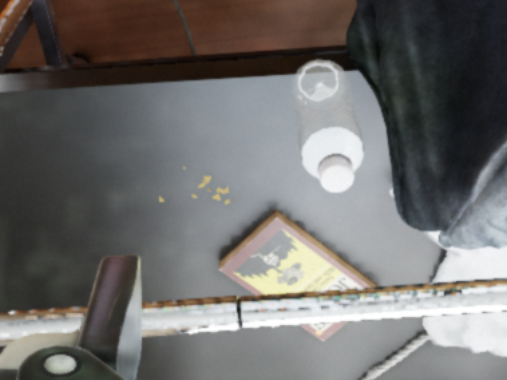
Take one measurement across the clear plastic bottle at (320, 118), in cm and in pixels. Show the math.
Physical size ≈ 5.8 cm
Endpoints: (295, 123), (355, 112)
Apparent size = √((355 - 295)² + (123 - 112)²) = 61 px
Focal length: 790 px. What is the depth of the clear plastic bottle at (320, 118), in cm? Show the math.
Depth = focal length · physical size / apparent size = 790 · 5.8 / 61 = 75.1 cm
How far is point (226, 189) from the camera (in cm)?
94.1
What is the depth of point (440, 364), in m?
1.09
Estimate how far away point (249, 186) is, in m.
0.94
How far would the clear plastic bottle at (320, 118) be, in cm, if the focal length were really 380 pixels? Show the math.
Depth = focal length · physical size / apparent size = 380 · 5.8 / 61 = 36.1 cm
